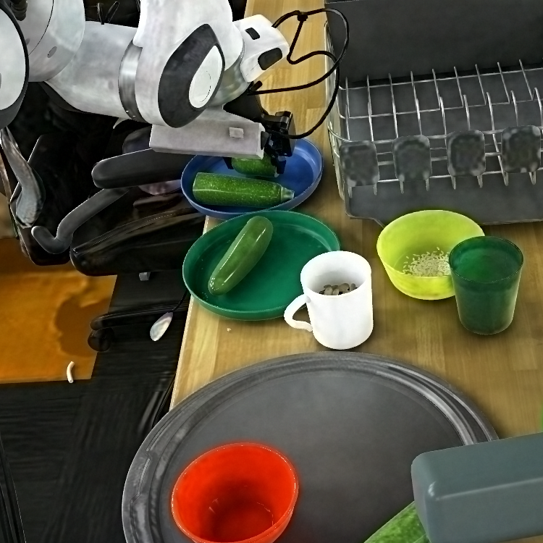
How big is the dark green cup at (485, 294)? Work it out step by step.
True size: about 10.3 cm
Edge pixels: (485, 236), (485, 334)
Size in pixels = 334 - 236 = 98 px
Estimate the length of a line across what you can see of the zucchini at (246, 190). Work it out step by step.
True size: about 12.9 cm
Edge pixels: (192, 187), (293, 194)
Size in pixels = sqrt((293 - 192)^2 + (194 - 187)^2) = 101 px
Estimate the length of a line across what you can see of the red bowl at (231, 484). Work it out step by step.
True size: about 10.9 cm
Edge pixels: (171, 499), (296, 499)
Size in pixels = 296 - 171 = 125 px
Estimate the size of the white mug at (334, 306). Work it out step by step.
True size: about 10.1 cm
Edge pixels: (319, 342), (356, 254)
Size in pixels = sqrt((356 - 319)^2 + (342 - 254)^2) = 95 px
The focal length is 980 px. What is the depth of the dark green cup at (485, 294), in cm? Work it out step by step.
Depth = focal length * true size / size in pixels = 980 * 10.3 / 98 = 103.0 cm
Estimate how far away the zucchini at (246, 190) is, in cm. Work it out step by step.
Depth = focal length * true size / size in pixels = 980 * 12.9 / 101 = 125.2 cm
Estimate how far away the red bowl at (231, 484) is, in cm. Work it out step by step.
Depth = focal length * true size / size in pixels = 980 * 10.9 / 125 = 85.5 cm
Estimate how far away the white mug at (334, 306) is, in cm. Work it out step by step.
Depth = focal length * true size / size in pixels = 980 * 10.1 / 95 = 104.2 cm
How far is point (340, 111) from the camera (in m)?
1.342
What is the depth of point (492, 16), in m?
1.321
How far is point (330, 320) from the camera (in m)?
1.008
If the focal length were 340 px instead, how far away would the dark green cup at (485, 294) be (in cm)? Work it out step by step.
Depth = focal length * true size / size in pixels = 340 * 10.3 / 98 = 35.7 cm
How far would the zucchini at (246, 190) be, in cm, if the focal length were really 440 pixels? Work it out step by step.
Depth = focal length * true size / size in pixels = 440 * 12.9 / 101 = 56.2 cm
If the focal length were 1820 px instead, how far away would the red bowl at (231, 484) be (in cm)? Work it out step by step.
Depth = focal length * true size / size in pixels = 1820 * 10.9 / 125 = 158.7 cm
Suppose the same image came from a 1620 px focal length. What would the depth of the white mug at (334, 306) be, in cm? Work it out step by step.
Depth = focal length * true size / size in pixels = 1620 * 10.1 / 95 = 172.2 cm
